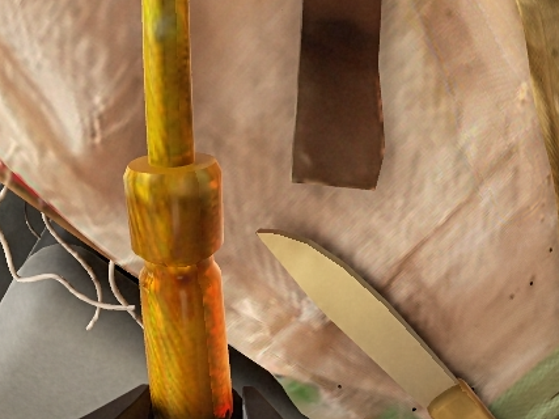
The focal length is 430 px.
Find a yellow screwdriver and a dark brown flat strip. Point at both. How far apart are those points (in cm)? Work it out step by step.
Yellow screwdriver: at (161, 214), depth ≈ 6.8 cm
Dark brown flat strip: at (321, 123), depth ≈ 10.3 cm
Offset in the image plane ≈ 4.2 cm
Depth offset = 10.3 - 6.8 = 3.5 cm
Straight-line distance = √(offset in the image plane² + depth offset²) = √(4.2² + 3.5²) = 5.5 cm
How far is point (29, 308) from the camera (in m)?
0.265
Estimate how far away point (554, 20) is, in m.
0.083
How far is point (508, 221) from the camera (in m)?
0.119
